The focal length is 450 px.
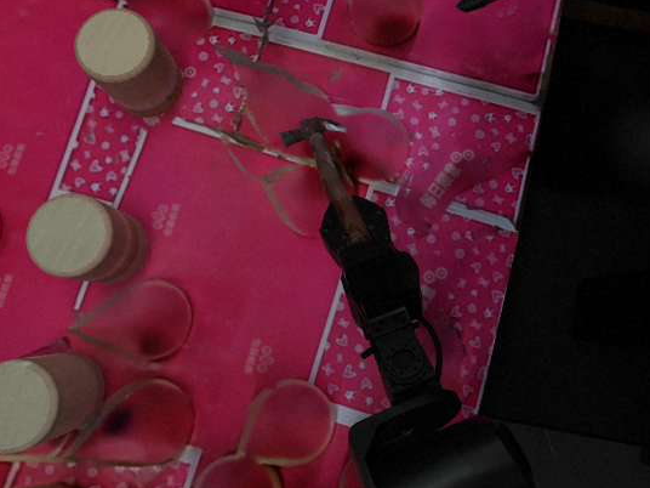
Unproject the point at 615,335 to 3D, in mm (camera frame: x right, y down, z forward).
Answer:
(581, 184, 877)

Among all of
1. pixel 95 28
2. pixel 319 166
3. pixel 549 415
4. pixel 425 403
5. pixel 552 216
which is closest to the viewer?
pixel 425 403

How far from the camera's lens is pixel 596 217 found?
1.09 metres

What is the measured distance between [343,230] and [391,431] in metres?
0.24

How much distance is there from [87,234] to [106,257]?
41 mm

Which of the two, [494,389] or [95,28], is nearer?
[95,28]

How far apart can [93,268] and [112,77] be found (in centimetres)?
29.2

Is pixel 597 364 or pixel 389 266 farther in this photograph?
pixel 597 364

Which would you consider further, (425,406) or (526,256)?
(526,256)

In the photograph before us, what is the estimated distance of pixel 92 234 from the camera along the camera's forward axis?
0.67 m

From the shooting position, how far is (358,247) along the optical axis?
39.0 cm

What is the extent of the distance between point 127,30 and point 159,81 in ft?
0.27

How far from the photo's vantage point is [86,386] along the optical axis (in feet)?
2.34

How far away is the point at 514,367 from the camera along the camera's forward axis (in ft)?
3.41

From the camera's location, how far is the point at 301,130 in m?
0.70

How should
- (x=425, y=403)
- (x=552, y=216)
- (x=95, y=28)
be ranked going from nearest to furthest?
1. (x=425, y=403)
2. (x=95, y=28)
3. (x=552, y=216)

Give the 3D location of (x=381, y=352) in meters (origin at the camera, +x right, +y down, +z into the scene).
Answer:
(0.050, 0.096, 0.398)

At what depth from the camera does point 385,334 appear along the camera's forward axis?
407 millimetres

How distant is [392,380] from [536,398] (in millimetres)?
814

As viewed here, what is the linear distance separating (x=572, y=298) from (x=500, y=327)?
19.2cm

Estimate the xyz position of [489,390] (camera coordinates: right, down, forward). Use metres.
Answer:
(0.384, 0.341, 1.035)

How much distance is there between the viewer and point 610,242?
1.08m

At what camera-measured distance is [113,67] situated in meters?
0.71
